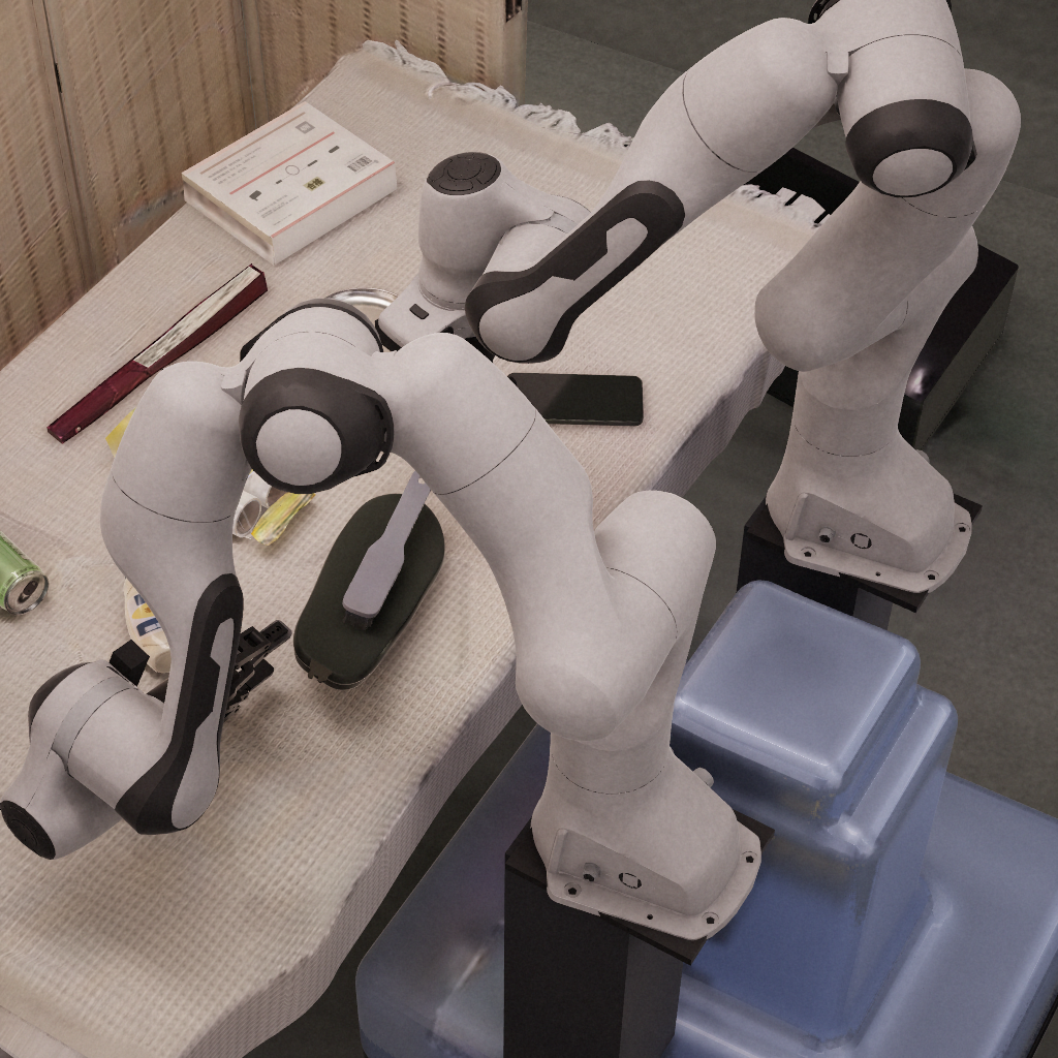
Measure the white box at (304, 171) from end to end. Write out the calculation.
Physical span ~ 21.3 cm
Edge pixels: (218, 225), (359, 137)
Span in pixels = sqrt((359 - 218)**2 + (225 - 137)**2) = 166 px
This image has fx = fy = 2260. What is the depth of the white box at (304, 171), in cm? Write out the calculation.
Distance from the camera = focal length * physical span / span in pixels = 2260 * 21.3 / 166 = 290.0 cm
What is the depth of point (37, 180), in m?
2.842
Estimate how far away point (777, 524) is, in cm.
245.7
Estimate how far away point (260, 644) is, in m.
2.182
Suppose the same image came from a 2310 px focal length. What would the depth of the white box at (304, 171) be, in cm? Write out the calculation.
Distance from the camera = focal length * physical span / span in pixels = 2310 * 21.3 / 166 = 296.4 cm
